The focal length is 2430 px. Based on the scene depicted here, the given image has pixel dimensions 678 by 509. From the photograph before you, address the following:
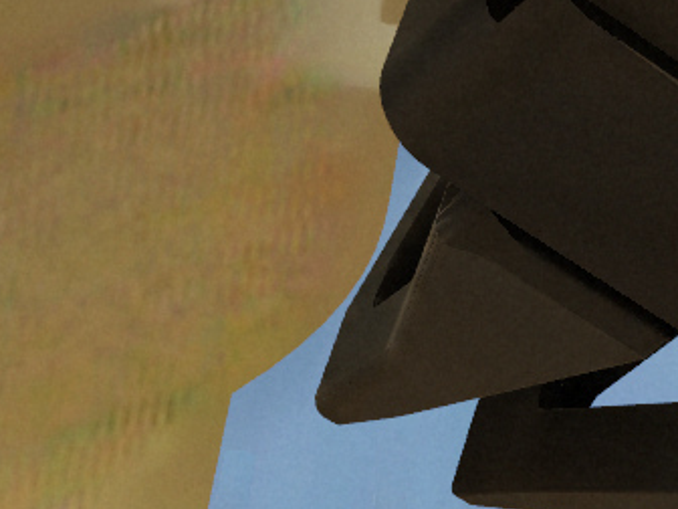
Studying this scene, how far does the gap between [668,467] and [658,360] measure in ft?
0.20

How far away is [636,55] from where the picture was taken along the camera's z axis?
16.2 centimetres

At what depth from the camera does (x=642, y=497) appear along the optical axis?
224 millimetres

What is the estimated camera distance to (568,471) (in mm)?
237

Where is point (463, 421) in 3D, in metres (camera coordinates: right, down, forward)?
(0.014, 0.019, 0.278)

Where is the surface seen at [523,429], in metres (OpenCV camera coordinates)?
(0.019, 0.018, 0.252)

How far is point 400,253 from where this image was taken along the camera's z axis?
0.812ft

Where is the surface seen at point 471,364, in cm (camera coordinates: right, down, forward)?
(1.1, 1.0, 21.1)

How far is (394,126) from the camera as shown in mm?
176

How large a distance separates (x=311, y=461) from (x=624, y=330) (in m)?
0.10

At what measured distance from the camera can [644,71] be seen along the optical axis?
6.43 inches

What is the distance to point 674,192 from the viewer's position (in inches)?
6.84

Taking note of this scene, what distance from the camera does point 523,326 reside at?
19.4 centimetres

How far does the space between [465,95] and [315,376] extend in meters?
0.12

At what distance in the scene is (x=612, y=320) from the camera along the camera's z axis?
0.18 metres
